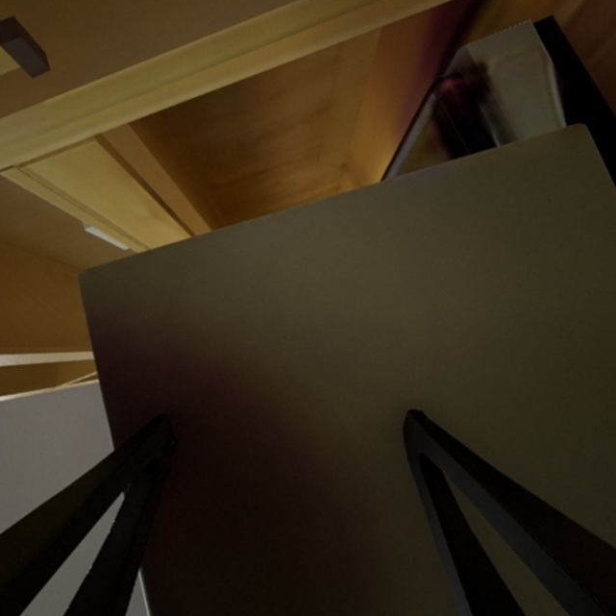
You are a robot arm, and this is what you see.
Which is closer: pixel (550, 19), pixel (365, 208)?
pixel (365, 208)

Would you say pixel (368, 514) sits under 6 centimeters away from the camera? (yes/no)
no

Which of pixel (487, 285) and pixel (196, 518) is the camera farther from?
pixel (487, 285)

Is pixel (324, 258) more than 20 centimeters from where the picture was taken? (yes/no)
no

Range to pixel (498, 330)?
about 11 centimeters

